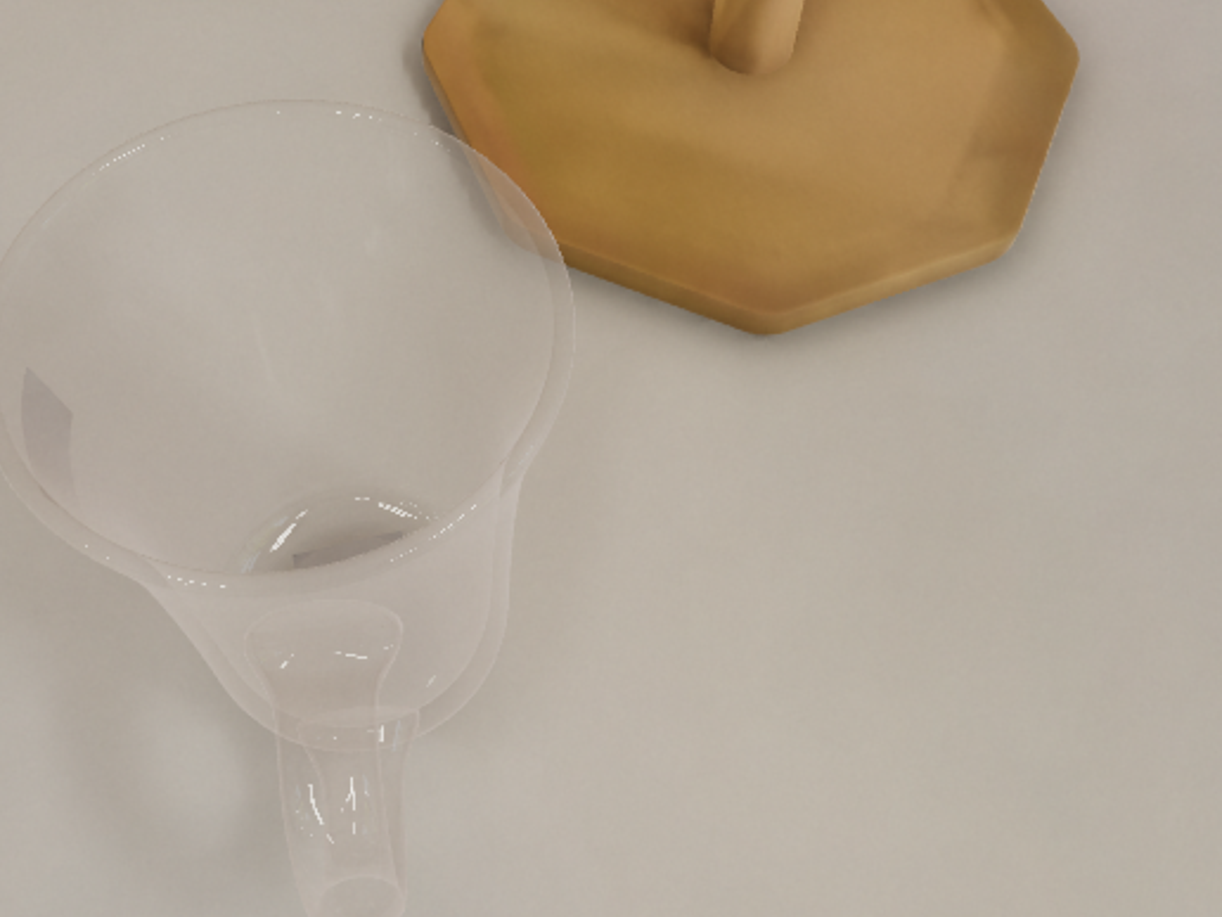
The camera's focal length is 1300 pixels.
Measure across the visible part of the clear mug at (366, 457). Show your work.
Real size ≈ 6.7 cm
Edges: (159, 601), (575, 313)
Size in the image = √((575 − 159)² + (601 − 313)²) = 506 px
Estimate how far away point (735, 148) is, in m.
0.316
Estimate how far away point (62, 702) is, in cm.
26.3
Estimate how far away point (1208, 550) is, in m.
0.279
